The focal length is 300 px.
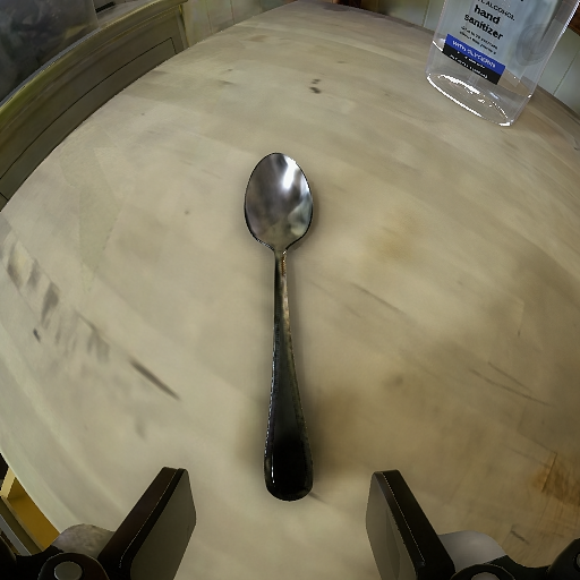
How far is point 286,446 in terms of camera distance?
0.106 metres

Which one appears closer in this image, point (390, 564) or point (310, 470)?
point (390, 564)

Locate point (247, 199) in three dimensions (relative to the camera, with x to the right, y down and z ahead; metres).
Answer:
(-0.022, -0.047, 0.148)

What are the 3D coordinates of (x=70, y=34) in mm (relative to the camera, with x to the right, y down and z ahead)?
(-442, -515, 317)

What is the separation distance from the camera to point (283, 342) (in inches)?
4.66

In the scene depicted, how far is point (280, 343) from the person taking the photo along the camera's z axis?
4.66 inches

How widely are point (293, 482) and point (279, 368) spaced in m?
0.047

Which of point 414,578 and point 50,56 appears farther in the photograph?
point 50,56

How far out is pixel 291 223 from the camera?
0.149 m

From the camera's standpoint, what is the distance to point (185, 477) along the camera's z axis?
62mm

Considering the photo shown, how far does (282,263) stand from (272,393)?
57 millimetres

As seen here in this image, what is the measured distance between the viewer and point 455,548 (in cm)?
3.4

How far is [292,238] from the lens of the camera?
143 millimetres

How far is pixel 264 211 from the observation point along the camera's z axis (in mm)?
151

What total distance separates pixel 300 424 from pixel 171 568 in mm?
74

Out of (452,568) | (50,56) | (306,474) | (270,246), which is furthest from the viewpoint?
(50,56)

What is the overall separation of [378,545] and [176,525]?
0.048m
